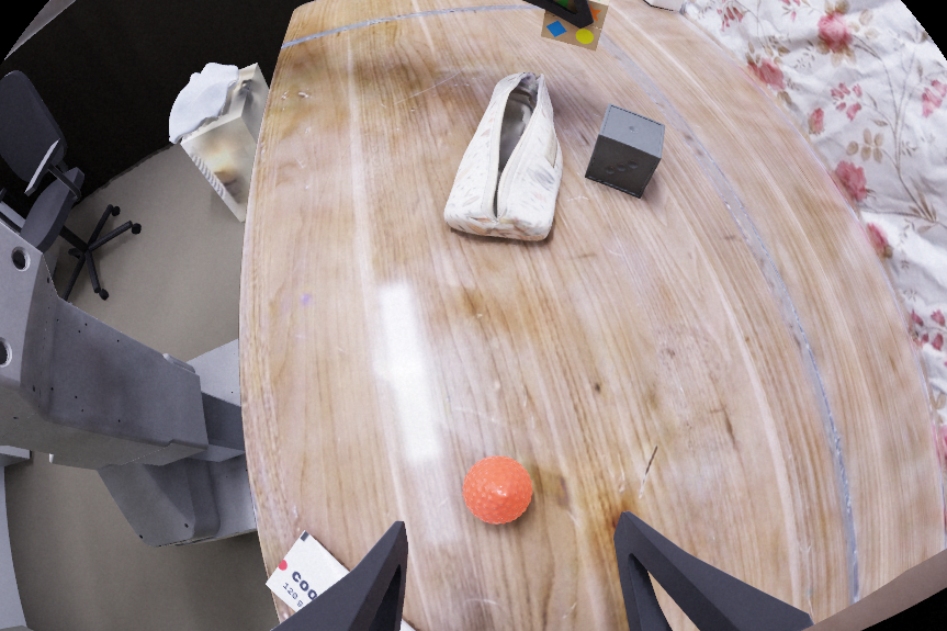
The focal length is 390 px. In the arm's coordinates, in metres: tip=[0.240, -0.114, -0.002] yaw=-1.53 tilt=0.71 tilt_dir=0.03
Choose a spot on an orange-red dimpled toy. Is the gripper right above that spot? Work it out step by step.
Orange-red dimpled toy: at (495, 487)
Spot straight below the gripper: (499, 513)
Offset right in the image ≈ -0.002 m
Offset up in the image ≈ 0.014 m
Image right, in the arm's axes = (cos(yaw), sin(yaw)) = (cos(-1.53), sin(-1.53)) = (0.041, -0.999)
Image up, in the arm's axes = (-sin(yaw), cos(yaw)) = (0.999, 0.041)
Move = offset right · image right + offset up · image up = -0.002 · (0.041, -0.999) + 0.014 · (0.999, 0.041) = (0.014, 0.003) m
Goal = tip + move = (0.240, -0.114) + (0.014, 0.003) = (0.254, -0.111) m
Length of the move = √(0.014² + 0.003²) = 0.014 m
Lined up (within 0.02 m)? 0.014 < 0.02, so yes
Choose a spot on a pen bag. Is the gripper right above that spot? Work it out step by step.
Pen bag: at (528, 179)
Spot straight below the gripper: (499, 513)
Offset right in the image ≈ 0.029 m
Offset up in the image ≈ 0.236 m
Image right, in the arm's axes = (cos(yaw), sin(yaw)) = (cos(-1.53), sin(-1.53)) = (0.041, -0.999)
Image up, in the arm's axes = (-sin(yaw), cos(yaw)) = (0.999, 0.041)
Move = offset right · image right + offset up · image up = 0.029 · (0.041, -0.999) + 0.236 · (0.999, 0.041) = (0.237, -0.019) m
Goal = tip + move = (0.240, -0.114) + (0.237, -0.019) = (0.477, -0.133) m
Length of the move = √(0.237² + (-0.019)²) = 0.238 m
Lined up (within 0.02 m)? 0.238 ≥ 0.02, so no
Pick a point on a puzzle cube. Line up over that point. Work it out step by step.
Puzzle cube: at (552, 23)
Spot straight below the gripper: (499, 513)
Offset right in the image ≈ 0.054 m
Offset up in the image ≈ 0.368 m
Image right, in the arm's axes = (cos(yaw), sin(yaw)) = (cos(-1.53), sin(-1.53)) = (0.041, -0.999)
Image up, in the arm's axes = (-sin(yaw), cos(yaw)) = (0.999, 0.041)
Move = offset right · image right + offset up · image up = 0.054 · (0.041, -0.999) + 0.368 · (0.999, 0.041) = (0.370, -0.039) m
Goal = tip + move = (0.240, -0.114) + (0.370, -0.039) = (0.610, -0.153) m
Length of the move = √(0.370² + (-0.039)²) = 0.372 m
Already lined up (within 0.02 m)? 0.372 ≥ 0.02, so no
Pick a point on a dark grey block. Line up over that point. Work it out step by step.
Dark grey block: at (624, 164)
Spot straight below the gripper: (499, 513)
Offset right in the image ≈ 0.112 m
Offset up in the image ≈ 0.259 m
Image right, in the arm's axes = (cos(yaw), sin(yaw)) = (cos(-1.53), sin(-1.53)) = (0.041, -0.999)
Image up, in the arm's axes = (-sin(yaw), cos(yaw)) = (0.999, 0.041)
Move = offset right · image right + offset up · image up = 0.112 · (0.041, -0.999) + 0.259 · (0.999, 0.041) = (0.263, -0.101) m
Goal = tip + move = (0.240, -0.114) + (0.263, -0.101) = (0.503, -0.215) m
Length of the move = √(0.263² + (-0.101)²) = 0.282 m
Already lined up (within 0.02 m)? 0.282 ≥ 0.02, so no
